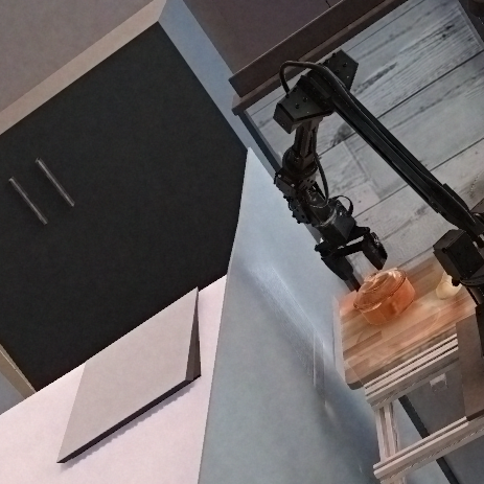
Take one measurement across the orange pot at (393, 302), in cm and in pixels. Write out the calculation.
Real size: about 8.1 cm
Opposite edges: (365, 318), (407, 280)
Size in pixels = sqrt((407 - 365)^2 + (318 - 280)^2) = 57 px
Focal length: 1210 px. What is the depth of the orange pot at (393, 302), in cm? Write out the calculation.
Depth = focal length * real size / size in pixels = 1210 * 8.1 / 57 = 171.9 cm
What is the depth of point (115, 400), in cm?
165.2
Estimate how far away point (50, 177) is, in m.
2.44
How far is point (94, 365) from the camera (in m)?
1.83
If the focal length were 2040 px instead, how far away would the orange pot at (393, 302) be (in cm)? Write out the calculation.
Depth = focal length * real size / size in pixels = 2040 * 8.1 / 57 = 289.9 cm
